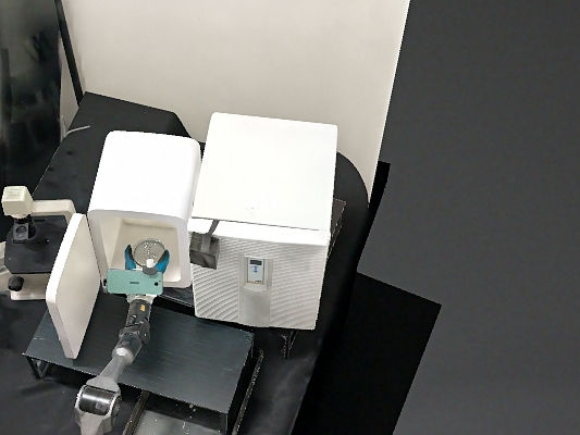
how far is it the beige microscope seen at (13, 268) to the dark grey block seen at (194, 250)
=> around 0.75m
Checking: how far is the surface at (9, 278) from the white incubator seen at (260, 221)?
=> around 0.95m
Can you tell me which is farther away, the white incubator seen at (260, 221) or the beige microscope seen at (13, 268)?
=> the beige microscope
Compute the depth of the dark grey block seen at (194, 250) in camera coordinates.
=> around 2.02m
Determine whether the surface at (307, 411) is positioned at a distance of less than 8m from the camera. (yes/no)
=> yes
